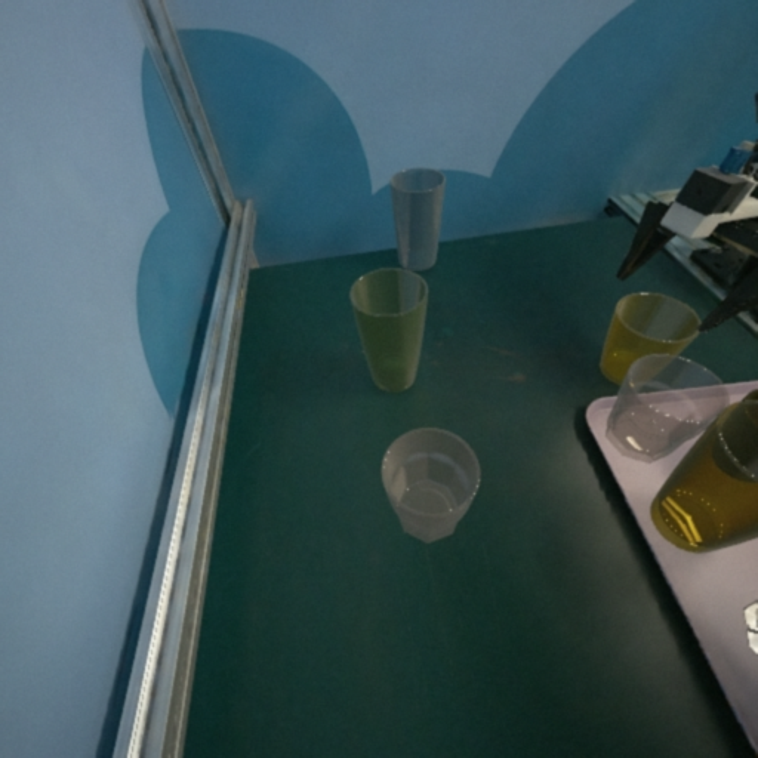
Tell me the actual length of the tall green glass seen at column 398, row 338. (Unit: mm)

152

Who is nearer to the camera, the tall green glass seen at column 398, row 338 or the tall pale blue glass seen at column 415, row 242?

tall green glass

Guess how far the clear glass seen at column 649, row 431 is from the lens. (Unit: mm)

375

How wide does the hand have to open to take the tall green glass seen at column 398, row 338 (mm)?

71

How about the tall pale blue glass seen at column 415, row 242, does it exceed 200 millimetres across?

nope

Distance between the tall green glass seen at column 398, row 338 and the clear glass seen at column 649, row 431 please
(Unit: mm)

258

